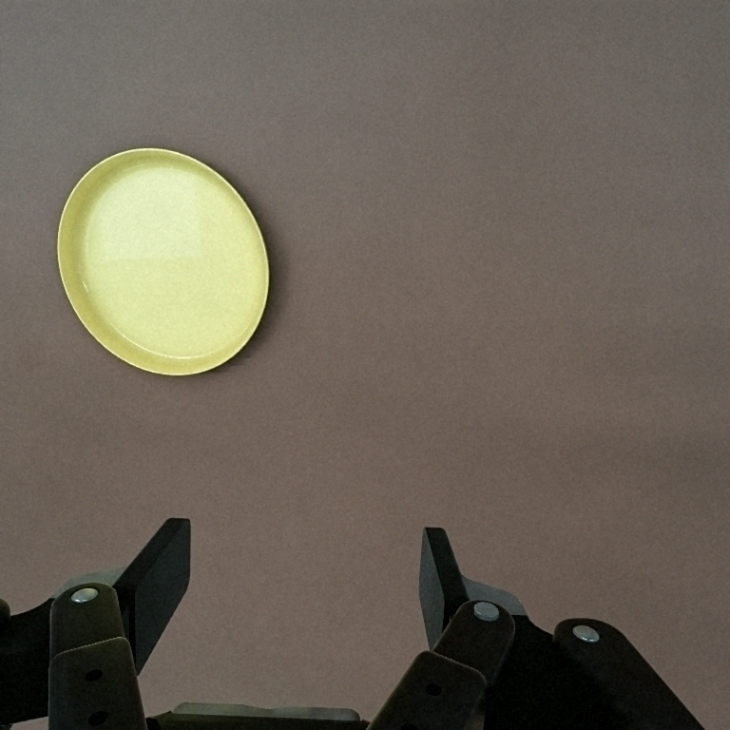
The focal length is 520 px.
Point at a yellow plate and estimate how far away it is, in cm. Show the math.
Position in the image: (201, 266)
Endpoints: (80, 179), (245, 344)
Span in the image = sqrt((245 - 80)**2 + (344 - 179)**2) = 233 px
Actual span ~ 18.5 cm
Distance = focal length * actual span / span in the image = 520 * 18.5 / 233 = 41.3 cm
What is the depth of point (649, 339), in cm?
40.6
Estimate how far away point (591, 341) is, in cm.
41.3
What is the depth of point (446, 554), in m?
0.134
